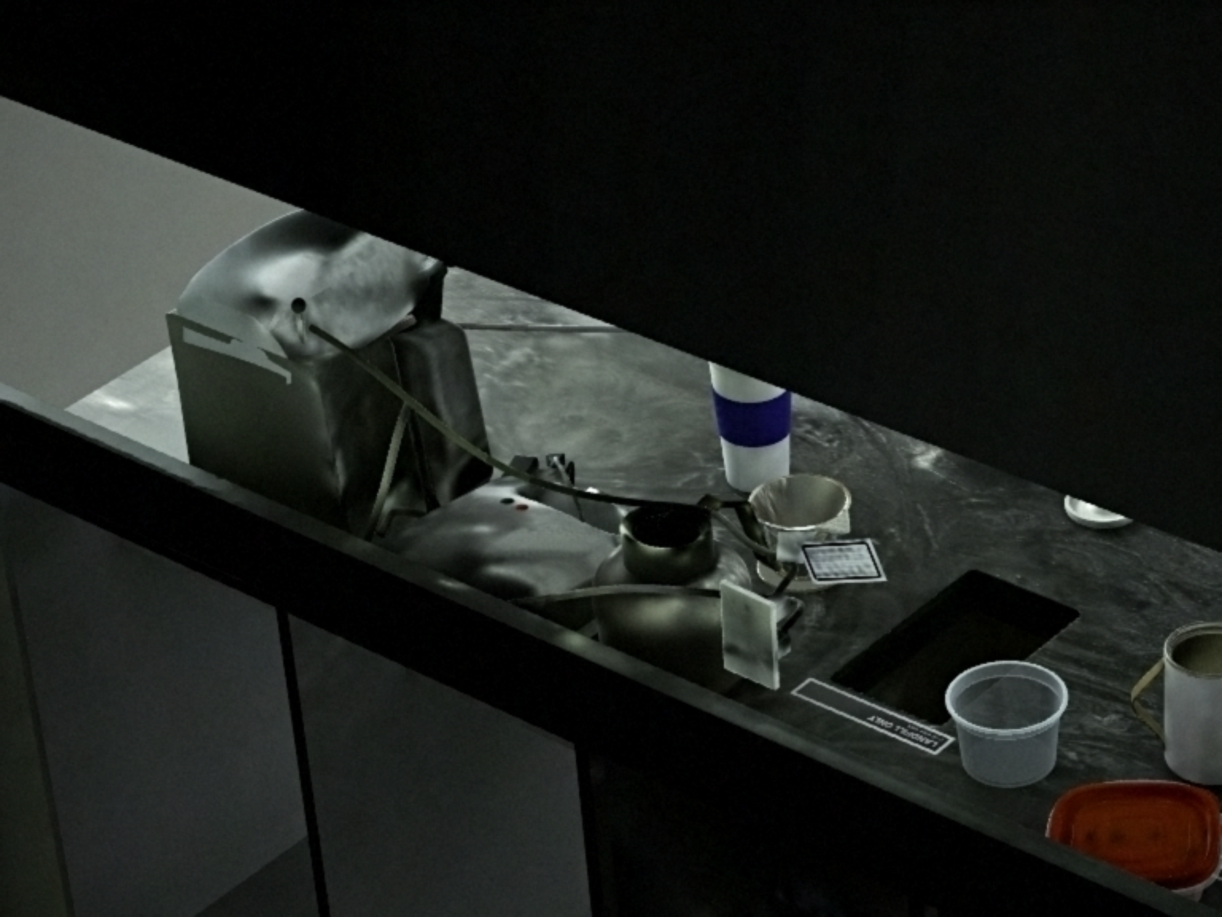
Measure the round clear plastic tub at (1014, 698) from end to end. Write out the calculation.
Actual span: about 12.9 cm
Edge pixels: (1006, 661), (1006, 788)
Span in the image = 788 - 661 = 127 px
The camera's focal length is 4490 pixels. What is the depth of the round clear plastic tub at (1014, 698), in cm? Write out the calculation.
Distance from the camera = focal length * actual span / span in the image = 4490 * 12.9 / 127 = 456.1 cm
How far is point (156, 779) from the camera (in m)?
5.350
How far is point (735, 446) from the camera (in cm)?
477.6
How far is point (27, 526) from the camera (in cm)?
504.6
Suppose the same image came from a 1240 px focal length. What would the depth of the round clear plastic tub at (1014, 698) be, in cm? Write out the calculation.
Distance from the camera = focal length * actual span / span in the image = 1240 * 12.9 / 127 = 126.0 cm
